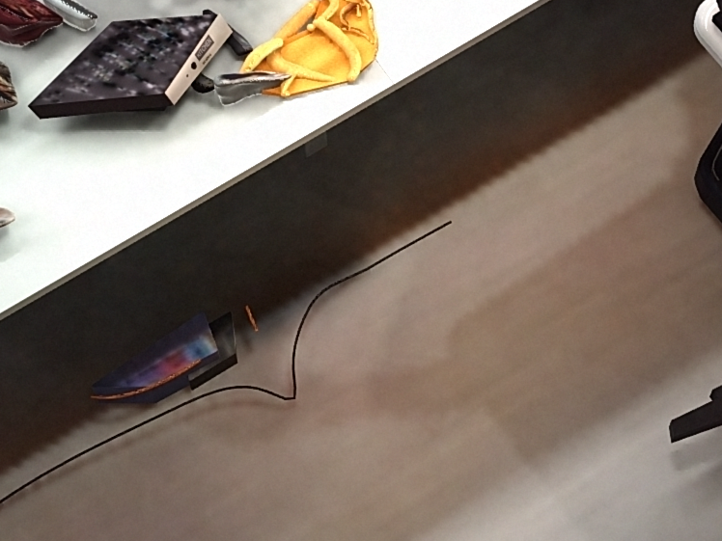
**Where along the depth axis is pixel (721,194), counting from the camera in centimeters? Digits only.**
393

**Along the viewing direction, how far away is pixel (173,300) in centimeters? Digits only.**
399

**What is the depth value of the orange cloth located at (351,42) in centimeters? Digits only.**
331

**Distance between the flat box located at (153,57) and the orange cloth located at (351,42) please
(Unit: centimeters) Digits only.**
31

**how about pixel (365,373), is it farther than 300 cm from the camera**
Yes.

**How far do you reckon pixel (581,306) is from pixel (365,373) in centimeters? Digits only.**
43

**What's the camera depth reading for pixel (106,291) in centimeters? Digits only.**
399

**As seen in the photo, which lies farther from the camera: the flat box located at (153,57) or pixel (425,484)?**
pixel (425,484)

